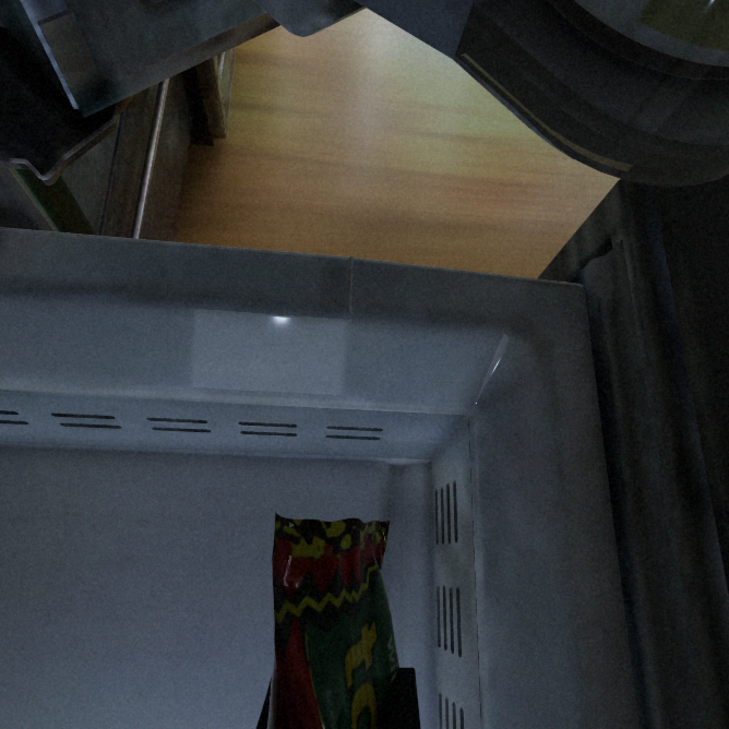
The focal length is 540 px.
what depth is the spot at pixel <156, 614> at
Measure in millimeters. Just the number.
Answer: 279
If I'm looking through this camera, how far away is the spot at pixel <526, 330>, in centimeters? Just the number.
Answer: 22.5
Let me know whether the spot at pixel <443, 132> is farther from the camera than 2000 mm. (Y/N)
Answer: N.
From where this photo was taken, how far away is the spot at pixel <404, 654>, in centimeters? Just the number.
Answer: 29.2
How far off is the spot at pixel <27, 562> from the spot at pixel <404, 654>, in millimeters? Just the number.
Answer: 207
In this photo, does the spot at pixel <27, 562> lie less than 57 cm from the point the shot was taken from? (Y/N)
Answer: Y.
